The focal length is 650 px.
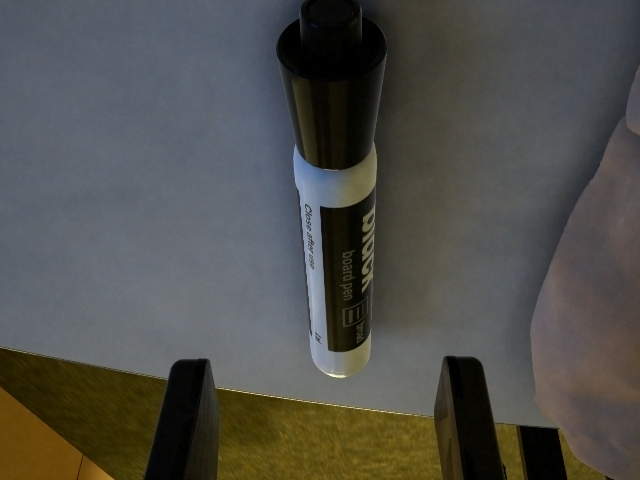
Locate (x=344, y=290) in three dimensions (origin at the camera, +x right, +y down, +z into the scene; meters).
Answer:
(0.006, 0.012, 0.157)

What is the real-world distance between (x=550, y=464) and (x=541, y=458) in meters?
0.02

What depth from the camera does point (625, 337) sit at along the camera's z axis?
154 millimetres

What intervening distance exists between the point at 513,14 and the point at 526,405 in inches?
7.12

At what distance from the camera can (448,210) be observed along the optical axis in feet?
0.53

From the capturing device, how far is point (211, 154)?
0.15 metres

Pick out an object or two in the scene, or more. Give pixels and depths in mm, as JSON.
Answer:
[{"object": "marker", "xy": [331, 227], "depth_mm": 137}]

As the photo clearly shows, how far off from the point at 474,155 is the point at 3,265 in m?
0.13

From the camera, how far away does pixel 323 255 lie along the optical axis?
14.6 cm

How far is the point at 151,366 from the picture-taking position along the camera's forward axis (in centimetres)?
23.5

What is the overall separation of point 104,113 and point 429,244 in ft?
0.28

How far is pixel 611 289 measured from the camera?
0.15m

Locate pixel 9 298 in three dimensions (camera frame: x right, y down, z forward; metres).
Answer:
(-0.095, 0.018, 0.200)

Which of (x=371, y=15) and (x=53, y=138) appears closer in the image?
(x=371, y=15)

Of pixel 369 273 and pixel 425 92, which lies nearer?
pixel 425 92

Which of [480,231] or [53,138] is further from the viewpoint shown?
[480,231]

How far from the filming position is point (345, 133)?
4.55 inches

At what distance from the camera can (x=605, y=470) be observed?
0.22 meters
